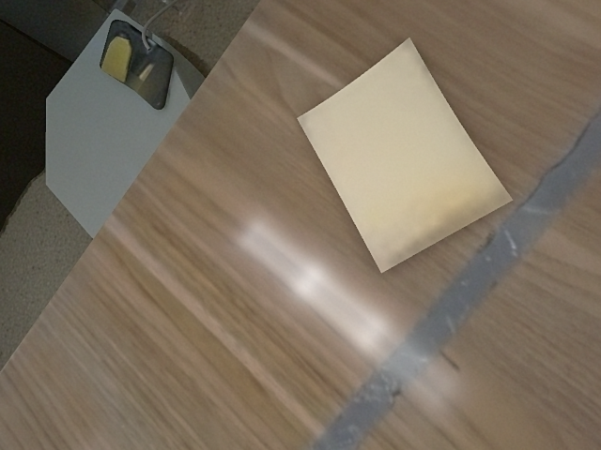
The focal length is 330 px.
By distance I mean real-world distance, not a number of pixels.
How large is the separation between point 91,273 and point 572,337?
1.001 feet

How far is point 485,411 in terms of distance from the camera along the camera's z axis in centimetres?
17.8

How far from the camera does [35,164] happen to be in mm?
1340

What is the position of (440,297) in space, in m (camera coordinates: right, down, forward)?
(0.079, 0.041, 0.187)

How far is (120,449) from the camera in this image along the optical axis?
9.09 inches

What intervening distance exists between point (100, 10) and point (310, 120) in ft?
4.837

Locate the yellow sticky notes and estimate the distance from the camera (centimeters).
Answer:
(409, 148), 19.0 centimeters

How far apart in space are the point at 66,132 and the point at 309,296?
1129 millimetres

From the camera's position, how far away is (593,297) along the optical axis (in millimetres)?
170

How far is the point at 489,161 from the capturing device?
0.186 meters

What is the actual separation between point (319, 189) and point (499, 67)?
12.2cm

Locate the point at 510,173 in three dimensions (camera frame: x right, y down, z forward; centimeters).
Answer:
(11.5, -2.8, 18.3)

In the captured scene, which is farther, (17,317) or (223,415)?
(17,317)

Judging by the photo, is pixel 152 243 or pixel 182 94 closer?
pixel 152 243

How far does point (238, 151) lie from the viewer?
0.738 ft

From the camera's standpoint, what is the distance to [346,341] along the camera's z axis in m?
0.198

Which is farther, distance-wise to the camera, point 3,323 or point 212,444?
point 3,323

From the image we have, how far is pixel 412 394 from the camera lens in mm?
187
